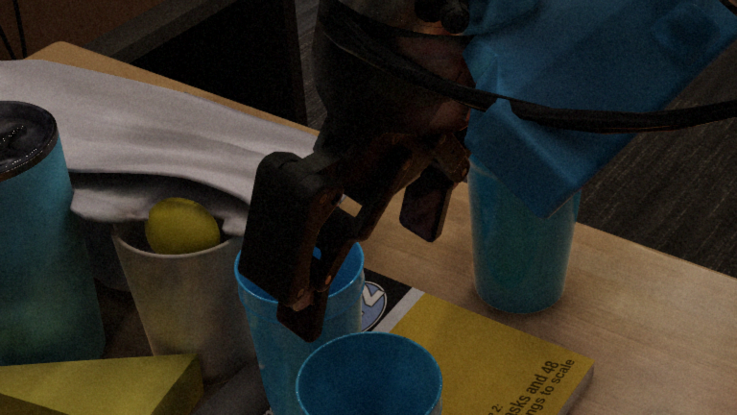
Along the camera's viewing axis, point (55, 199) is 68.1 cm out.
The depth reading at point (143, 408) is 68.7 cm.
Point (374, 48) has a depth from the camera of 38.5 cm.
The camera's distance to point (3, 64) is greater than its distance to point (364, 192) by 44.1 cm.
